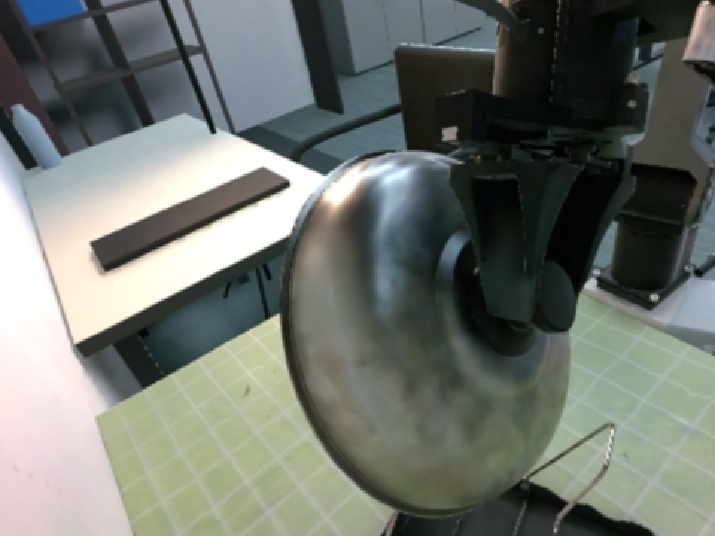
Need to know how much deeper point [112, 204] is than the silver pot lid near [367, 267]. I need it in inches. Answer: 40.4 in
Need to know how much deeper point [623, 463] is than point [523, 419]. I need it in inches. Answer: 7.6 in
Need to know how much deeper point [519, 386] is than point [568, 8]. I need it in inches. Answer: 1.8 in
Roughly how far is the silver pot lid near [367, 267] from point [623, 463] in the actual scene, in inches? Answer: 15.0 in
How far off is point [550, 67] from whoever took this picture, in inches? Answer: 8.1 in
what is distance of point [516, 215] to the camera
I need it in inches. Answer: 8.5 in
